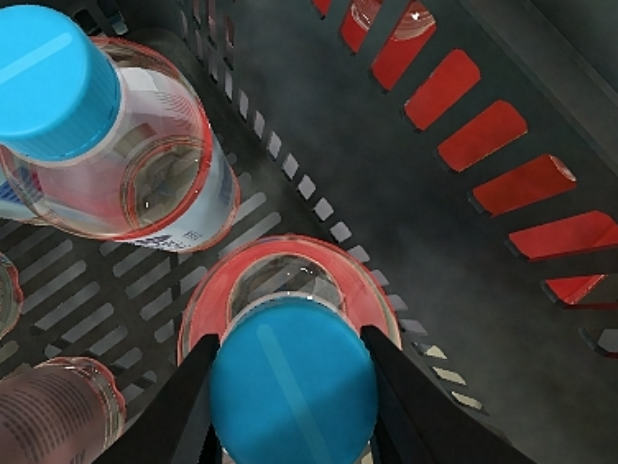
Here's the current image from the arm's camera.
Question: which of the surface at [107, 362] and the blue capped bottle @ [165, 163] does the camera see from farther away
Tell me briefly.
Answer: My answer is the surface at [107, 362].

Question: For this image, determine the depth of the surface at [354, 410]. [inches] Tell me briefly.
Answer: Its depth is about 3.7 inches.

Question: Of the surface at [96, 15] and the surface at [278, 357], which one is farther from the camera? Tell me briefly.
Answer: That would be the surface at [96, 15].

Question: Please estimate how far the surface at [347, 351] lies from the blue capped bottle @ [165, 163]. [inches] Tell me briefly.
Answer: They're about 2.8 inches apart.

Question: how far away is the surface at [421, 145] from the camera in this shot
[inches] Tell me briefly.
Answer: 5.9 inches or so.

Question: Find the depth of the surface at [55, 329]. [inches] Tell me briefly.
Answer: I'd estimate 11.8 inches.

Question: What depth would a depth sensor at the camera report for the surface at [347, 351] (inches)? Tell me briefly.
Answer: 3.8 inches from the camera.

